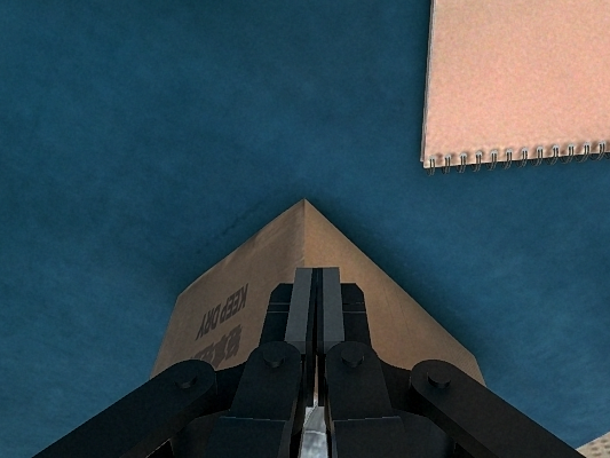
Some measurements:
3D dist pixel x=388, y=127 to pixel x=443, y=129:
3.2 centimetres
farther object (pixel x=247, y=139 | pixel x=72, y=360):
Pixel x=72, y=360
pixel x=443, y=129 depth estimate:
24.6 centimetres
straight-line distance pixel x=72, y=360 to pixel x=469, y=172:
35.8 centimetres
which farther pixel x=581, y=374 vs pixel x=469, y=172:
Pixel x=581, y=374
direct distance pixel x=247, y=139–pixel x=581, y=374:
38.8 centimetres
